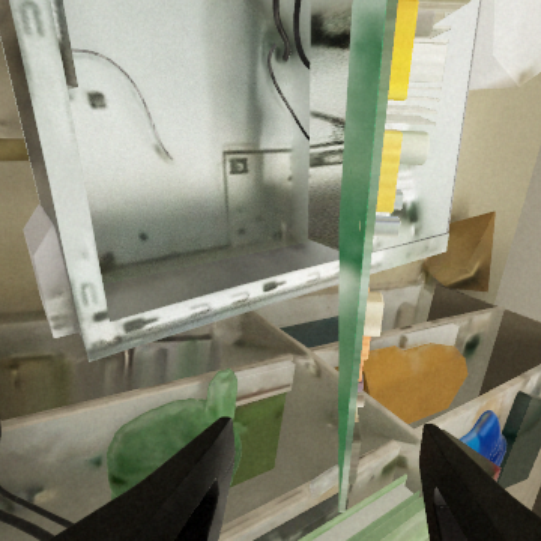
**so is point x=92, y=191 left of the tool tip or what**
Yep

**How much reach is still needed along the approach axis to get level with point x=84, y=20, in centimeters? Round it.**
Point x=84, y=20: 23cm.

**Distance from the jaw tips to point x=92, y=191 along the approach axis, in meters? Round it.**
Approx. 0.22m.

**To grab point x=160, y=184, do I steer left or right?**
Pretty sure it's left.

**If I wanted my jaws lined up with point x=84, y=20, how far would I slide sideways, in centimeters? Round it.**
I'd say 17cm to the left.

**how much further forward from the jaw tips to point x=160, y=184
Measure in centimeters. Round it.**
About 25cm along the axis.

